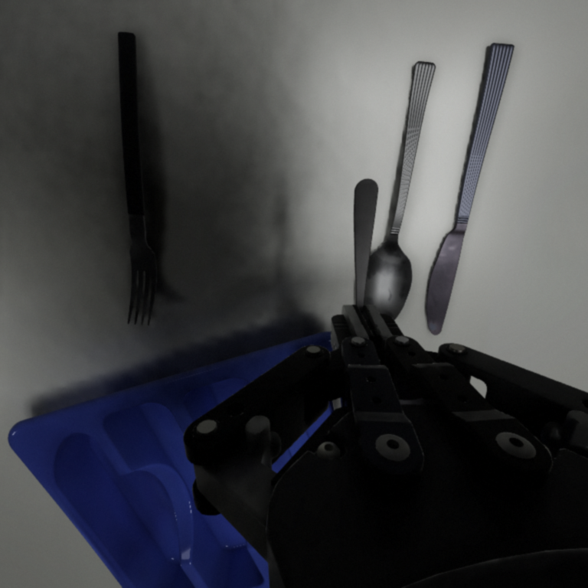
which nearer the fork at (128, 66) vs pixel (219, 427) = Pixel (219, 427).
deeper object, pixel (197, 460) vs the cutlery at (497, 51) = The cutlery at (497, 51).
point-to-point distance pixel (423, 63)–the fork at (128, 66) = 19cm.
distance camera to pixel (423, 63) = 21cm.
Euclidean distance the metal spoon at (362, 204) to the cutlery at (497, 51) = 16cm.
